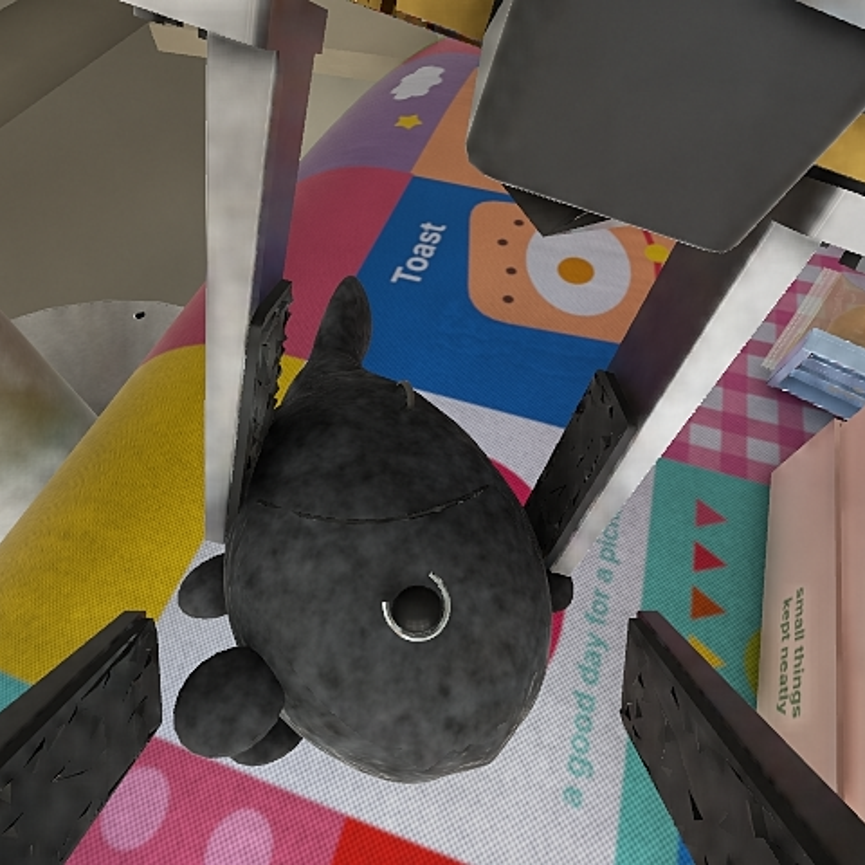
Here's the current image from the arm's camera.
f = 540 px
To be in line with the pale blue small box at column 817, row 370, the fingertips should slide 212 millimetres to the right.
The pale blue small box at column 817, row 370 appears at a camera distance of 281 millimetres.
Getting the TCP in line with pixel column 141, row 451 takes 143 millimetres to the left and 5 millimetres up.
